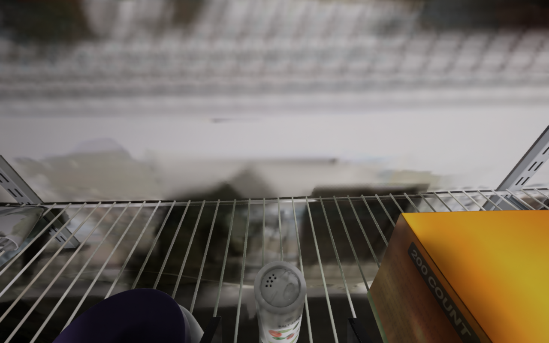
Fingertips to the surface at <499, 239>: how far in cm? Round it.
16

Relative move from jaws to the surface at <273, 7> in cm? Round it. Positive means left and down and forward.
(+1, -28, +9)

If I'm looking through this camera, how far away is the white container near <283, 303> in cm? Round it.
16

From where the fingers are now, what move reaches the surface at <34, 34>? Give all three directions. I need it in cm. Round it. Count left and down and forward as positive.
(+27, -25, +10)

